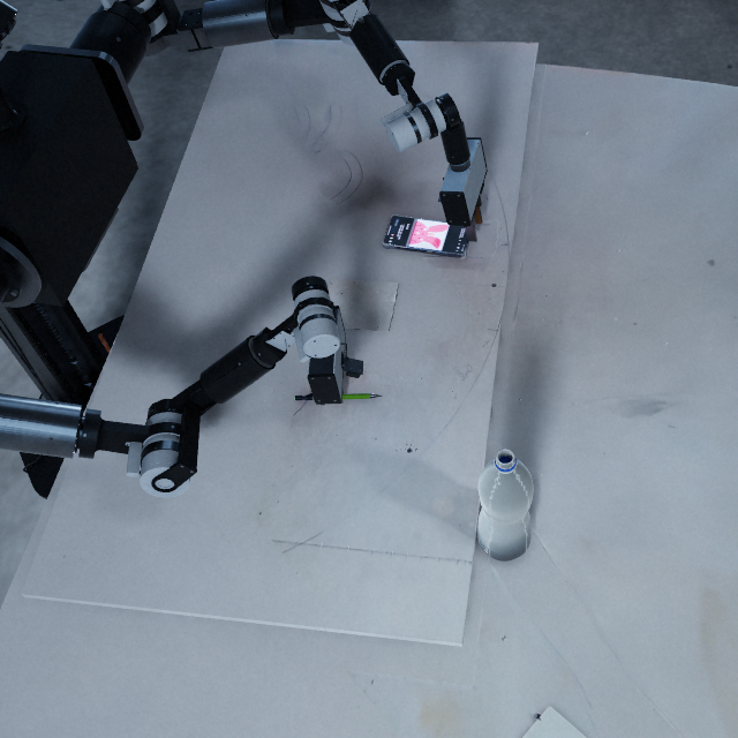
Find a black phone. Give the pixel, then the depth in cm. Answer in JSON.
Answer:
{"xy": [413, 236], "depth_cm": 198.1}

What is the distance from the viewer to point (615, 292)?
190.3 cm

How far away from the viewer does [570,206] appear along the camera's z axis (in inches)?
80.01

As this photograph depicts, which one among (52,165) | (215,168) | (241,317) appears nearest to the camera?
(52,165)

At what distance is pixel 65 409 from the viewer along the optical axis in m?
1.563

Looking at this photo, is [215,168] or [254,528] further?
[215,168]

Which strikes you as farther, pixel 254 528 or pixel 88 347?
pixel 88 347

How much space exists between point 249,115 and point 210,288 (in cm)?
48.7

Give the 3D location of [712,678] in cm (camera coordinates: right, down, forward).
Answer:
(50.7, 45.8, 149.4)

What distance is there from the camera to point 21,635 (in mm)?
1666

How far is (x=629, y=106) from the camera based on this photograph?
2168 mm

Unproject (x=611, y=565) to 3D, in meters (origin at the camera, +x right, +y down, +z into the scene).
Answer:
(0.386, 0.313, 1.609)

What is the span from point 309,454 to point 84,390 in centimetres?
82.3

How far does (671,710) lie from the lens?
58.11 inches

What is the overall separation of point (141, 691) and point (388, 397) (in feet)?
2.091

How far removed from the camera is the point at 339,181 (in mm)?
2107

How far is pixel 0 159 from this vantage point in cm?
155.6

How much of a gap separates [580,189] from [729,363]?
1.610ft
